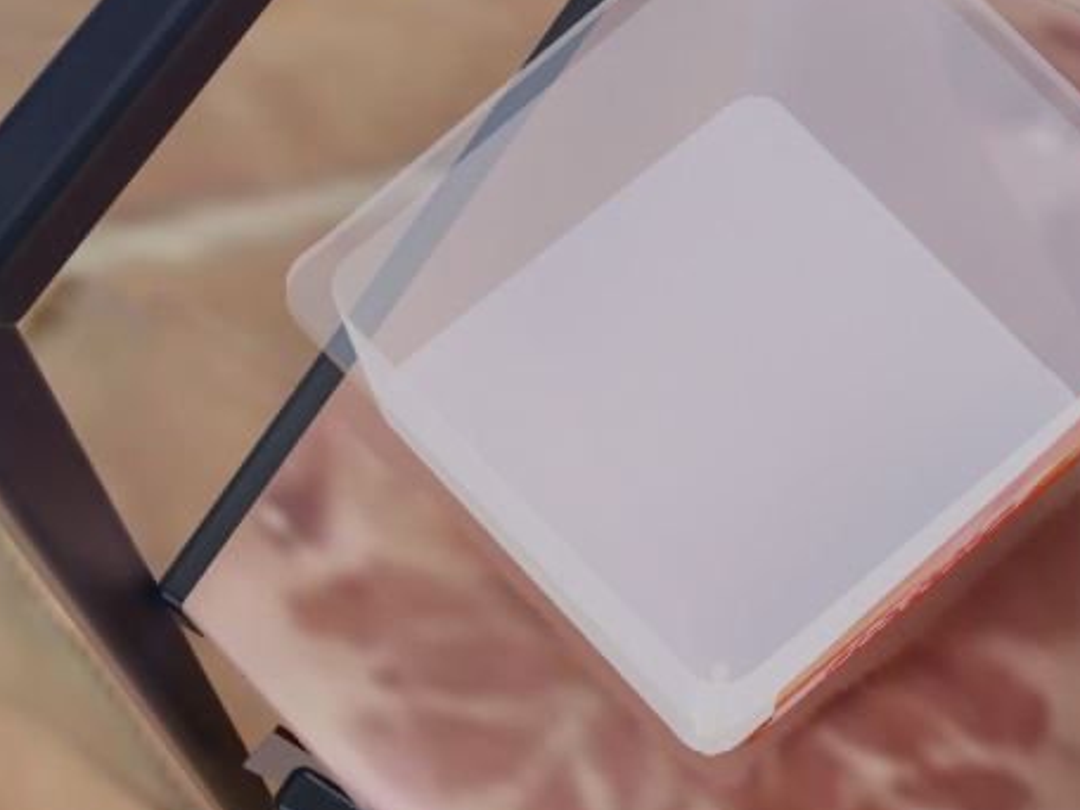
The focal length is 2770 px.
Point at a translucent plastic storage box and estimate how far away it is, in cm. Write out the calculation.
Pixel: (839, 382)
Edge pixels: (492, 537), (1032, 47)
Size in the image = sqrt((1032 - 492)^2 + (537 - 47)^2) = 729 px
Actual size ≈ 20.3 cm
Depth = focal length * actual size / size in the image = 2770 * 20.3 / 729 = 77.1 cm
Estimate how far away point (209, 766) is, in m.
1.005
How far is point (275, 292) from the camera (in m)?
1.354
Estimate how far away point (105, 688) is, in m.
1.288
